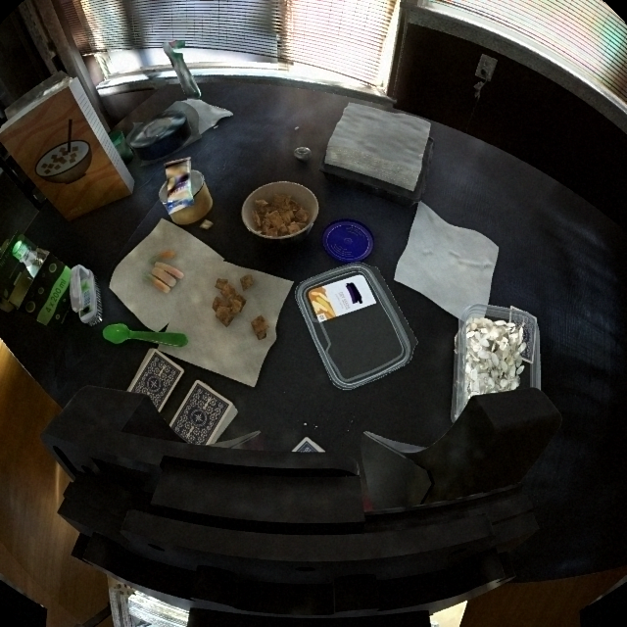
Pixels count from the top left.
Input: Forward gap along the gripper's axis between gripper tips and the transparent lid at (x=380, y=344) in centimetres?
Output: 23.2 cm.
Input: would 26 cm of forward travel leave the gripper short of the white napkin at (x=446, y=257)
Yes or no?
Output: Yes.
Input: Sideways distance, fingertips to the transparent lid at (x=380, y=344) in centimetres?
Output: 9.3 cm right.
Input: Can you tell me the distance from the gripper's fingers to the white paper at (x=240, y=350) in centimetres?
Output: 26.4 cm.
